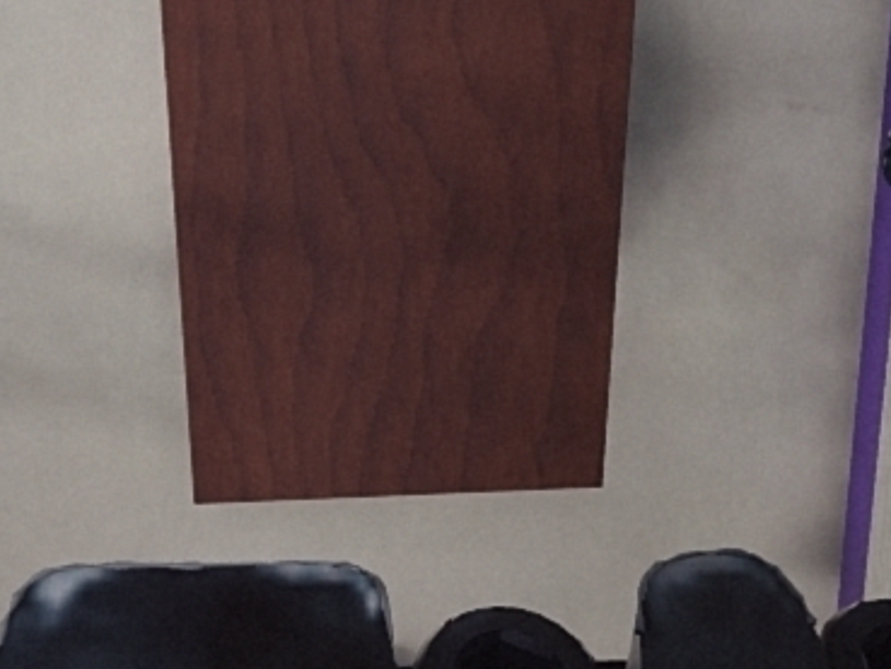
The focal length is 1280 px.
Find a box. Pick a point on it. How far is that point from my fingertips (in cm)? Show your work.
Where the fingertips would meet: pixel (425, 155), depth ≈ 11.2 cm
Box: pixel (370, 153), depth ≈ 15.6 cm
Ahead = object depth - fingertip depth = 15.6 - 11.2 = 4.4 cm
Right of the fingertips ≈ -0.3 cm
Down from the fingertips ≈ -0.3 cm
Total distance = sqrt(ahead^2 + right^2 + down^2) = sqrt(4.4^2 + (-0.3)^2 + (-0.3)^2) = 4.4 cm
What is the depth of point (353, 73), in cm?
15.2
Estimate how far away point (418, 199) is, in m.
0.16
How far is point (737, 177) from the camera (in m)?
0.23
